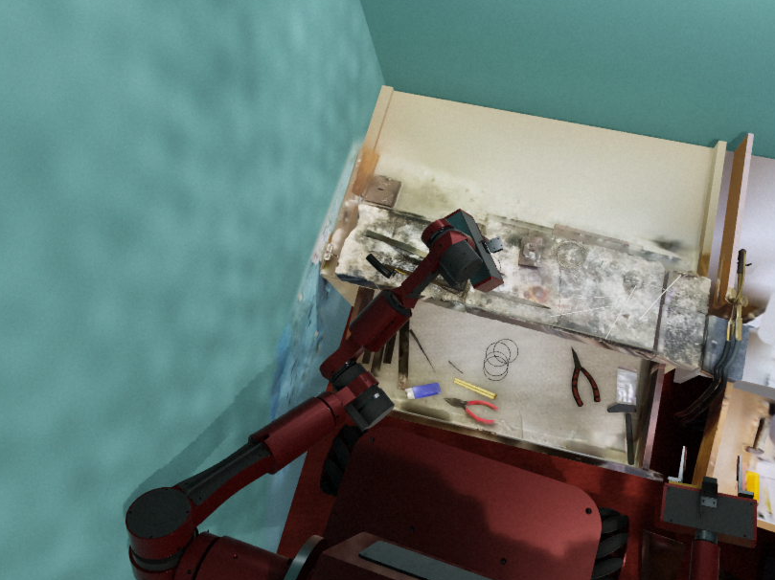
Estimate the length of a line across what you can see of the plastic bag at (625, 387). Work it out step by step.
Physical size ~ 8.7 cm
Edges: (625, 403), (627, 366)
Size in pixels = sqrt((627 - 625)**2 + (403 - 366)**2) = 37 px
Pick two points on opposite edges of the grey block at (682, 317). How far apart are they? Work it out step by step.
Physical size ~ 20.3 cm
Edges: (674, 366), (690, 274)
Size in pixels = sqrt((690 - 674)**2 + (366 - 274)**2) = 93 px
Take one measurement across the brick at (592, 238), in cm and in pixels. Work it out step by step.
Physical size ~ 17.1 cm
Edges: (553, 228), (629, 248)
Size in pixels = sqrt((629 - 553)**2 + (248 - 228)**2) = 79 px
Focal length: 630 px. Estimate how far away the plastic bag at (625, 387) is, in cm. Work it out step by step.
Distance from the camera = focal length * physical size / size in pixels = 630 * 8.7 / 37 = 148.1 cm
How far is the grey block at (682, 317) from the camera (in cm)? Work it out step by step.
Distance from the camera = focal length * physical size / size in pixels = 630 * 20.3 / 93 = 137.5 cm
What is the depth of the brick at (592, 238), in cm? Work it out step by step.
Distance from the camera = focal length * physical size / size in pixels = 630 * 17.1 / 79 = 136.4 cm
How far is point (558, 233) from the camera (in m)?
1.407
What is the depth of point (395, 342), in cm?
156.4
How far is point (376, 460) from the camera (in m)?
1.326
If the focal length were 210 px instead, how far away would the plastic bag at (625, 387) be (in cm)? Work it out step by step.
Distance from the camera = focal length * physical size / size in pixels = 210 * 8.7 / 37 = 49.4 cm
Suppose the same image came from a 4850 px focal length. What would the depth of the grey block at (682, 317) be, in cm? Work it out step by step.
Distance from the camera = focal length * physical size / size in pixels = 4850 * 20.3 / 93 = 1058.7 cm
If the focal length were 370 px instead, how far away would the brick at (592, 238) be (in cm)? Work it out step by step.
Distance from the camera = focal length * physical size / size in pixels = 370 * 17.1 / 79 = 80.1 cm
